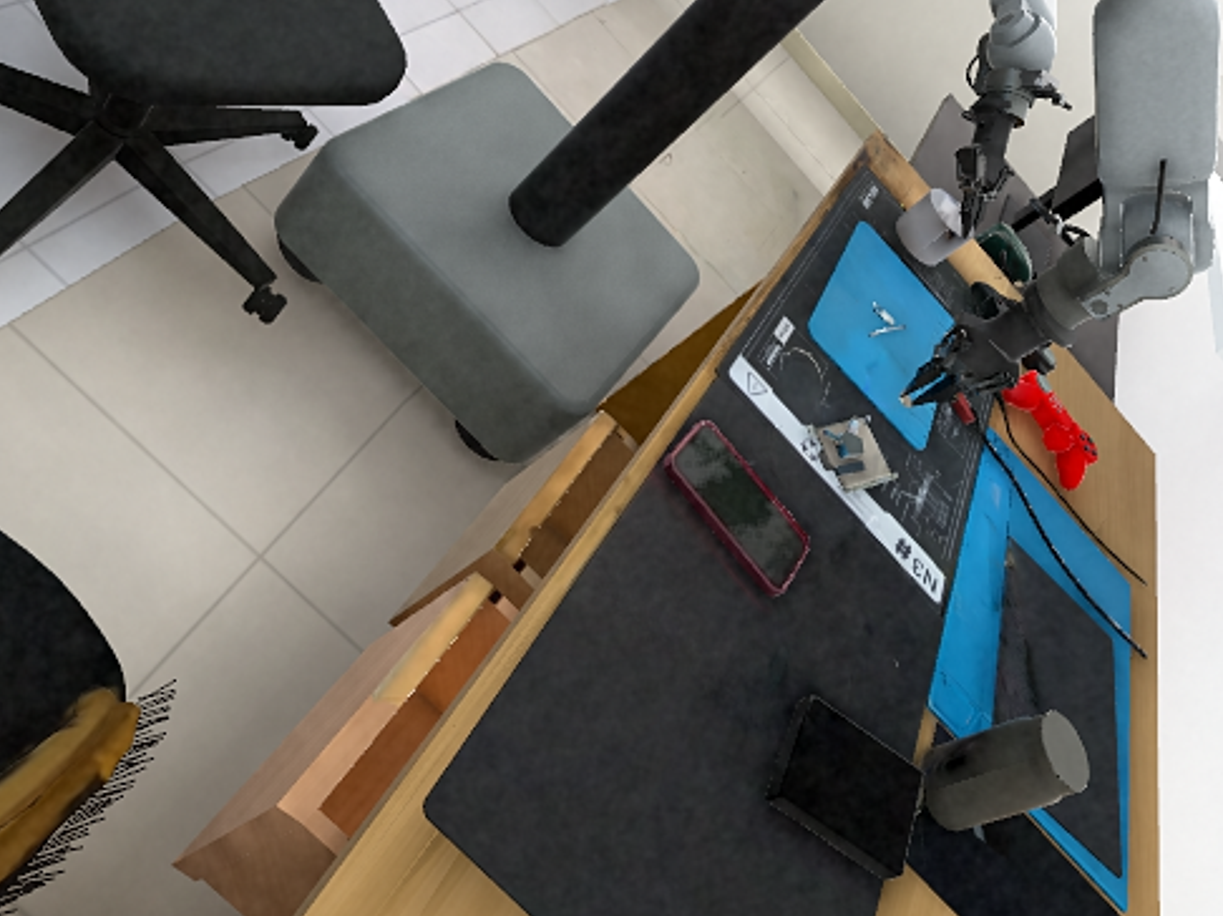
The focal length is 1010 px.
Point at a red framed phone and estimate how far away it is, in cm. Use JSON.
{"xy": [771, 562], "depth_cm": 85.5}
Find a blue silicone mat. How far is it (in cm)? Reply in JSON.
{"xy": [987, 544], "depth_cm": 114.1}
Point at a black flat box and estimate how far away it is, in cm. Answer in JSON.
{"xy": [871, 806], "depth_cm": 77.6}
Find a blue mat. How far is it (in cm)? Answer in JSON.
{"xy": [841, 343], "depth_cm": 114.3}
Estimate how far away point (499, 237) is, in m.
1.676
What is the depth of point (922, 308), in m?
1.335
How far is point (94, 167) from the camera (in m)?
1.438
